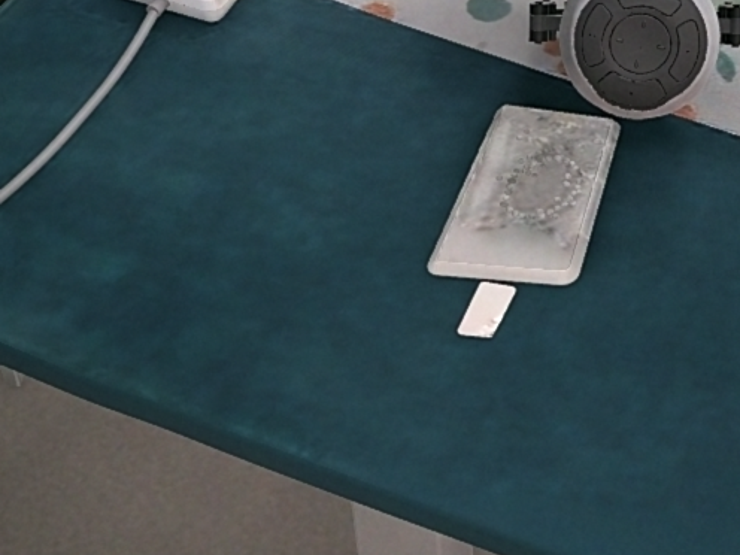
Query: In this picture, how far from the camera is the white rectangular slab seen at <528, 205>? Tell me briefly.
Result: Around 1.31 m.
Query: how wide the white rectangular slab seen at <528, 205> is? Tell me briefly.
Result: Looks like 0.09 m.
